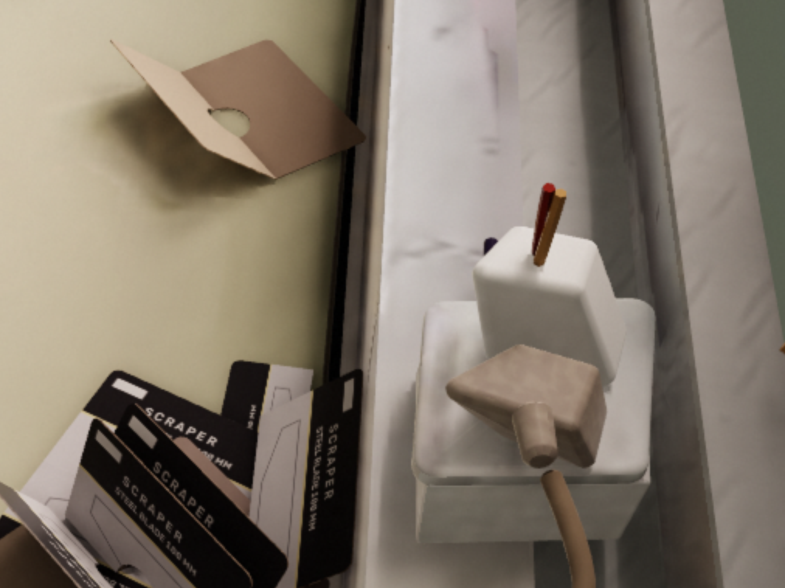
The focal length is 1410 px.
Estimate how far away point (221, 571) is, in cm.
61.2
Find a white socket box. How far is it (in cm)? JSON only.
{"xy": [508, 380], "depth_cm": 47.8}
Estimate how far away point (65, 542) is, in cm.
65.5
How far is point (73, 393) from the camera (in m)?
0.745
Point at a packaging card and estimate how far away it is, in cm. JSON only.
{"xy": [315, 497], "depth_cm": 65.4}
